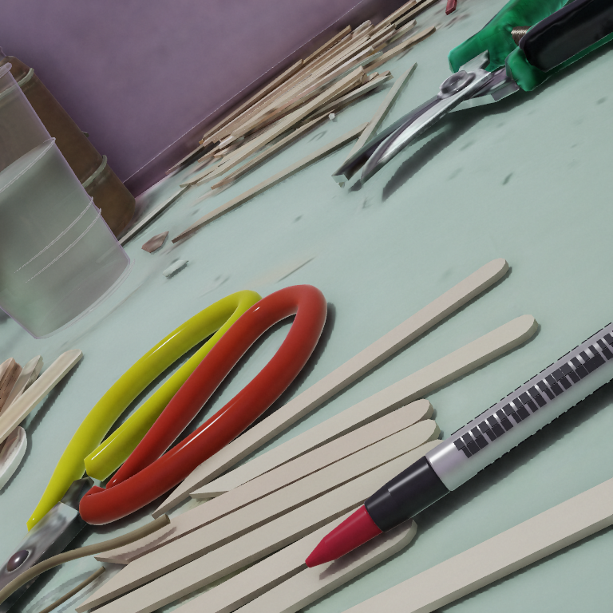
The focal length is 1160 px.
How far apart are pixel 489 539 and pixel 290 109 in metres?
0.444

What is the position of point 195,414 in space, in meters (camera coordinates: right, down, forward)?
(-0.034, 0.034, 0.358)

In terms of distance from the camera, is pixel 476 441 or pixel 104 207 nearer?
pixel 476 441

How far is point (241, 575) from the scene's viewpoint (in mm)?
259

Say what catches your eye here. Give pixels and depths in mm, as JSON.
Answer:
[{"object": "green pruning shears", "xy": [549, 37], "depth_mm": 396}, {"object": "marker pen", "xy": [393, 508], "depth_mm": 232}, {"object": "wooden stick", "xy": [323, 111], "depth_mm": 571}]

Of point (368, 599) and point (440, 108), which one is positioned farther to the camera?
point (440, 108)

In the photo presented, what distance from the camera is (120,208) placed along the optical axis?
0.662 metres

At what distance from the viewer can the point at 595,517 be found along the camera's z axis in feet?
0.654

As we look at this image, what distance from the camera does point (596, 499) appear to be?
0.666 ft

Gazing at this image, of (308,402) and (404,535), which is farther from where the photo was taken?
(308,402)

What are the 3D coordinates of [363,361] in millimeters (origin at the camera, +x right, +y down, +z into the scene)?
(15, 15, 310)

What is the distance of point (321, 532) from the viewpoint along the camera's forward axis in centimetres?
25.2

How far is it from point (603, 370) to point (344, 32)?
0.471 meters

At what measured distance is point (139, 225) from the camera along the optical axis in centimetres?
63.4

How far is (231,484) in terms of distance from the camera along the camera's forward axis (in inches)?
11.80

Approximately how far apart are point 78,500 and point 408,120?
18.9cm

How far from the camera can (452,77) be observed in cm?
42.9

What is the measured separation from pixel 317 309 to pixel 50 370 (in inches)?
7.09
